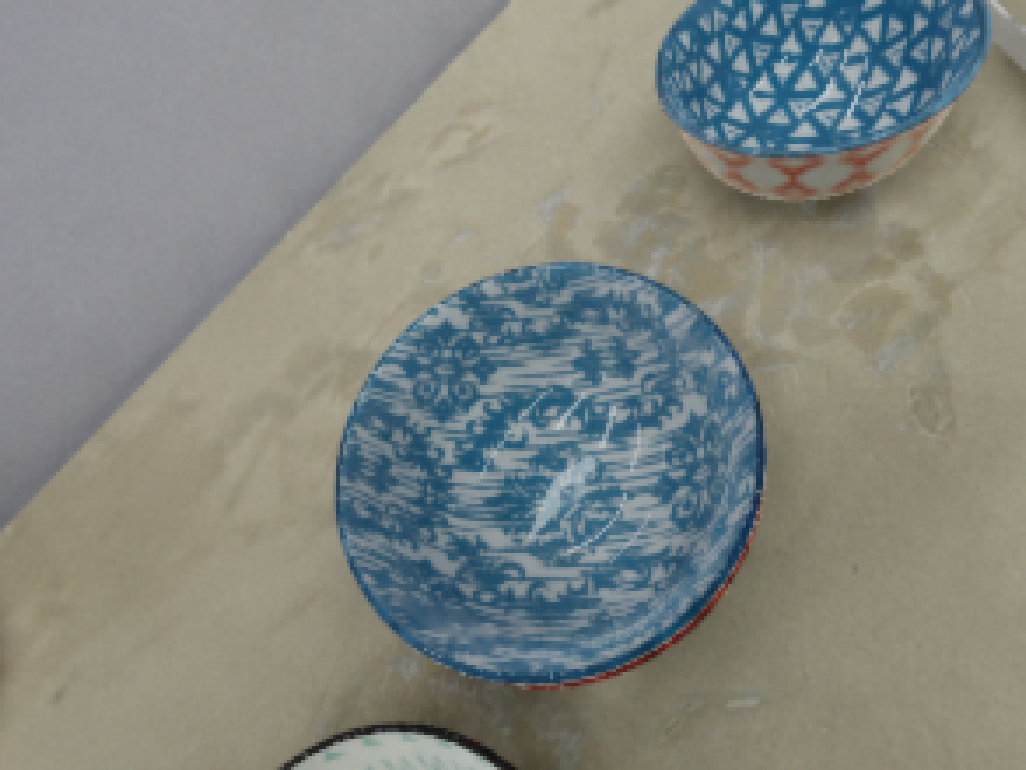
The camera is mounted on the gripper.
The depth of the patterned bowl near column 866, row 57 is 0.282 m.
The estimated width of the blue patterned bowl near column 576, row 544 is 0.118 m.
